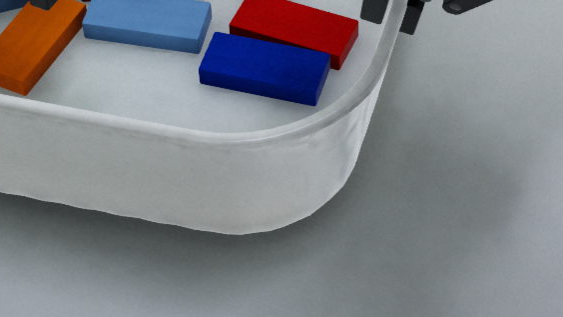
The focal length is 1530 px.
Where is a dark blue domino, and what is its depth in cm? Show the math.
Location: (254, 73)
Opposite edges: (203, 56), (325, 80)
Apparent size = √((325 − 203)² + (80 − 56)²) = 124 px
Real size ≈ 4.3 cm
Depth = focal length × real size ÷ apparent size = 1530 × 4.3 ÷ 124 = 53.1 cm
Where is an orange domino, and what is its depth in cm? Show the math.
Location: (49, 31)
Opposite edges: (9, 23), (54, 60)
Apparent size = √((54 − 9)² + (60 − 23)²) = 58 px
Real size ≈ 2.1 cm
Depth = focal length × real size ÷ apparent size = 1530 × 2.1 ÷ 58 = 55.4 cm
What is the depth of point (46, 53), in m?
0.53
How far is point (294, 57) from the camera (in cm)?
53.4
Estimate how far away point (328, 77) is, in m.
0.54
